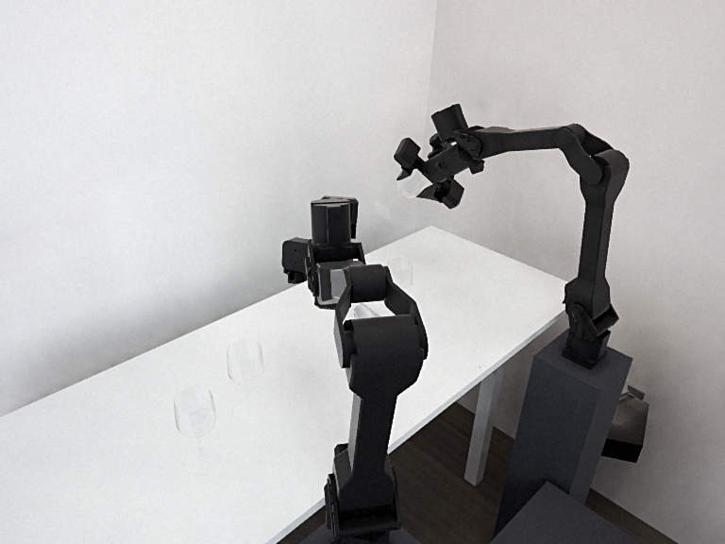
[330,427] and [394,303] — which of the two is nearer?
[394,303]

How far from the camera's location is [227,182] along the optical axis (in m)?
1.353

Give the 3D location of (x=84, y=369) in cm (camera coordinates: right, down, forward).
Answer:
(-59.7, 21.0, 127.3)

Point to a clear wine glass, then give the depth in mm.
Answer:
[410,187], 1348 mm

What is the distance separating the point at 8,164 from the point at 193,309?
53.1cm

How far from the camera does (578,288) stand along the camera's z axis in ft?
3.610

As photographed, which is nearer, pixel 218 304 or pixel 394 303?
pixel 394 303

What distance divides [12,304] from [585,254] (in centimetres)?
106.6

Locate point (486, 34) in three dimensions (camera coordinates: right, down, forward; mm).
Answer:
(323, -619, 1544)

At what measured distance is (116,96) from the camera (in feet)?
3.610

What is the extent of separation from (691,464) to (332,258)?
1244 millimetres

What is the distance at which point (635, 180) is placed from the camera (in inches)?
54.85

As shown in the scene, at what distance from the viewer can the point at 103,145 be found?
1118 millimetres

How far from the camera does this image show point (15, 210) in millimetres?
1050

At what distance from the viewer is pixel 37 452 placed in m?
0.916

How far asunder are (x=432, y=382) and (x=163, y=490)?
19.32 inches

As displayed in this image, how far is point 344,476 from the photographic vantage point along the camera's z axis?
706 millimetres

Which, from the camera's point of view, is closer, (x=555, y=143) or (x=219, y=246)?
(x=555, y=143)
